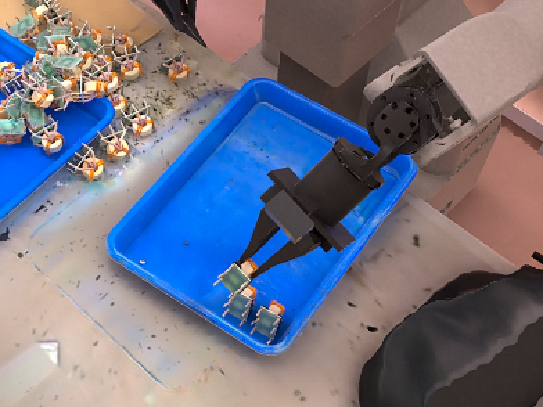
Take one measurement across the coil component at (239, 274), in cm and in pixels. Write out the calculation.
Actual size ≈ 3.9 cm
Edge pixels: (226, 287), (253, 262)
Size in the image = √((253 − 226)² + (287 − 262)²) = 37 px
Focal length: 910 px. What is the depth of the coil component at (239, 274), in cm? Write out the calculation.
Depth = focal length × actual size ÷ size in the image = 910 × 3.9 ÷ 37 = 95.9 cm
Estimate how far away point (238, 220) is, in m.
1.096
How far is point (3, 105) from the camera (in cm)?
114.9
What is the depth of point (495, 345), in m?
0.921
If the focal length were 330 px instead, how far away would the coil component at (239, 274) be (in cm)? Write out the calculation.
Depth = focal length × actual size ÷ size in the image = 330 × 3.9 ÷ 37 = 34.8 cm
